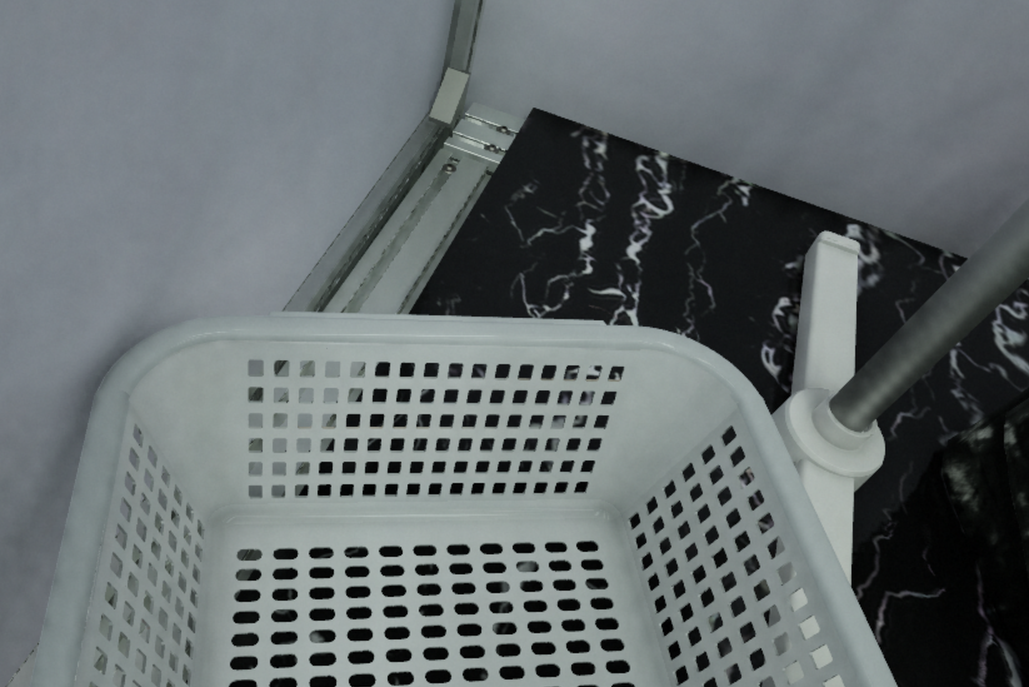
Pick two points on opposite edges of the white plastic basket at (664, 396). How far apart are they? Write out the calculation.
Real span ≈ 26.5 cm
Opposite edges: (57, 558), (837, 558)
Span in pixels = 837 − 57 = 780 px
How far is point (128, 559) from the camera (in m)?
0.273
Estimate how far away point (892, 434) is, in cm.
47.8
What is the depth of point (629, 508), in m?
0.390
